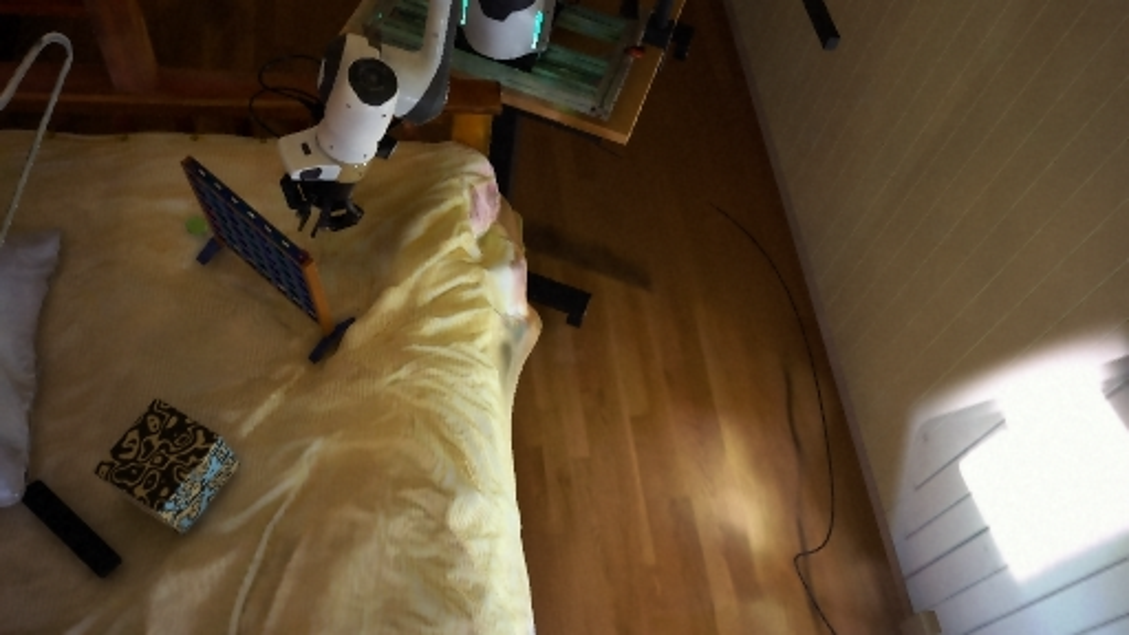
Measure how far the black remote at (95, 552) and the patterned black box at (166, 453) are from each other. 0.17 m.
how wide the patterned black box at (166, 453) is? 0.15 m.
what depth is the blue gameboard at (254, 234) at 1.40 m.
